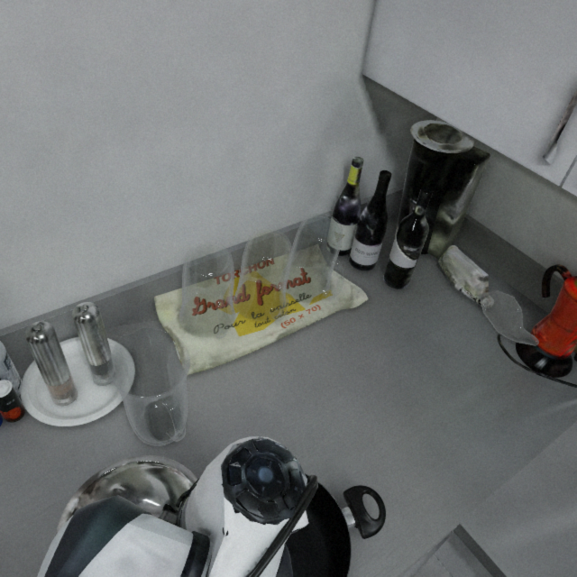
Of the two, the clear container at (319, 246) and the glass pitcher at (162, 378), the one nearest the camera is the glass pitcher.
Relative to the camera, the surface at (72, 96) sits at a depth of 31.9 inches.
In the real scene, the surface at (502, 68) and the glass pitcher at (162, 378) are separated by 33.7 inches, point to point.
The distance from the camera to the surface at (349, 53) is 43.1 inches.
